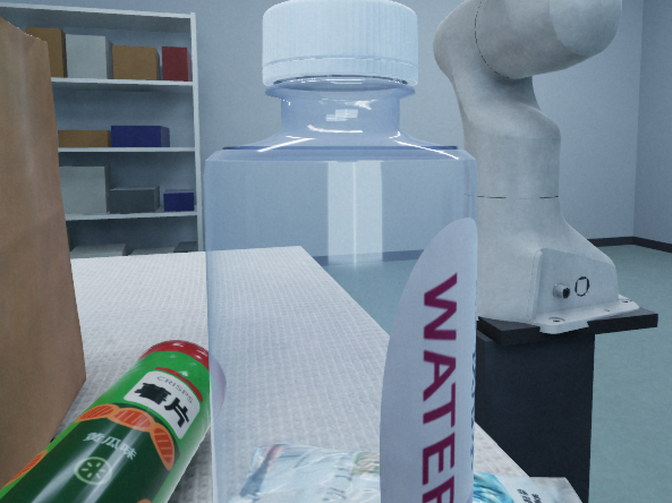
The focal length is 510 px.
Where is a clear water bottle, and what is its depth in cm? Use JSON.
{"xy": [337, 378], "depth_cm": 8.4}
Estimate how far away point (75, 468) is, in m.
0.22
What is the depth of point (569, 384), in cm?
58.5
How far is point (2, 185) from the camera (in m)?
0.31
